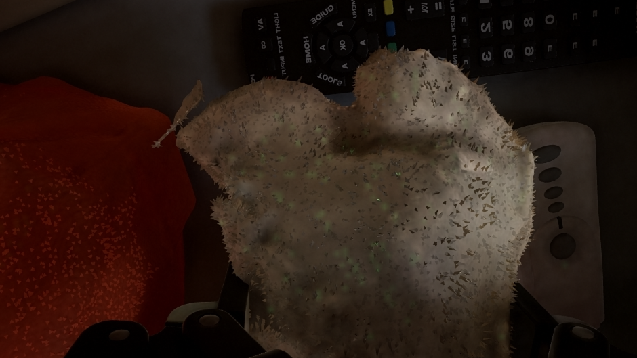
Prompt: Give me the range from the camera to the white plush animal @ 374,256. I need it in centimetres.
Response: 12 cm

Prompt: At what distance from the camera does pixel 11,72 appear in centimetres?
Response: 27 cm

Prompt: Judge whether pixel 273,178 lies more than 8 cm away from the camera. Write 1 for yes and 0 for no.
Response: 1

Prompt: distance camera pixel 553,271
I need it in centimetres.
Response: 28 cm

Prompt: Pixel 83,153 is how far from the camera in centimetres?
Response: 18 cm

